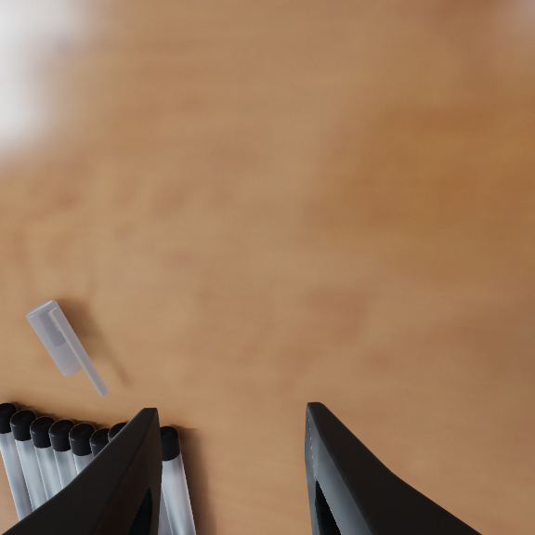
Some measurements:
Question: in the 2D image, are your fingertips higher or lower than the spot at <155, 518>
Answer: Higher.

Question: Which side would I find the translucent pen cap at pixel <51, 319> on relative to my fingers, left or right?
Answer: Left.

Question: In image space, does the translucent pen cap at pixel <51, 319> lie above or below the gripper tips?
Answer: Above.

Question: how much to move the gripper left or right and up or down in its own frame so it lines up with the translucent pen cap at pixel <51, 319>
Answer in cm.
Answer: 5.8 centimeters left; 1.8 centimeters down.

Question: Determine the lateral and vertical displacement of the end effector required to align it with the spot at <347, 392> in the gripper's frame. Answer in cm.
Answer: 3.3 centimeters right; 2.8 centimeters down.

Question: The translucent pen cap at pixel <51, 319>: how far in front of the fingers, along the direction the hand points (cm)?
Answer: 7.4 centimeters.

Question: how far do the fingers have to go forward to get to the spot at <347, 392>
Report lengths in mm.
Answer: 45 millimeters.

